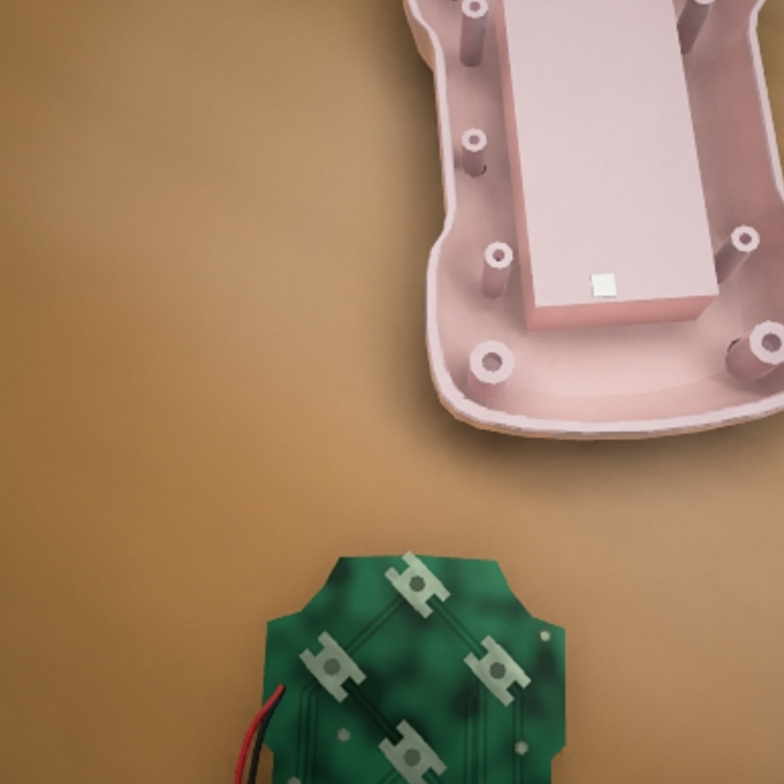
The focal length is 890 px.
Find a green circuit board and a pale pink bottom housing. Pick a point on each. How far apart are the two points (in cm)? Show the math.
Green circuit board: pixel (456, 720), depth ≈ 11.5 cm
Pale pink bottom housing: pixel (651, 195), depth ≈ 12.1 cm
Difference across the image ≈ 7.4 cm
Depth difference = 12.1 - 11.5 = 0.6 cm
Total distance = sqrt(difference across the image^2 + depth difference^2) = sqrt(7.4^2 + 0.6^2) = 7.4 cm
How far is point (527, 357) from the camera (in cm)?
12.7
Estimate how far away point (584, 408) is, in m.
0.12
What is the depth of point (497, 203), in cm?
13.2
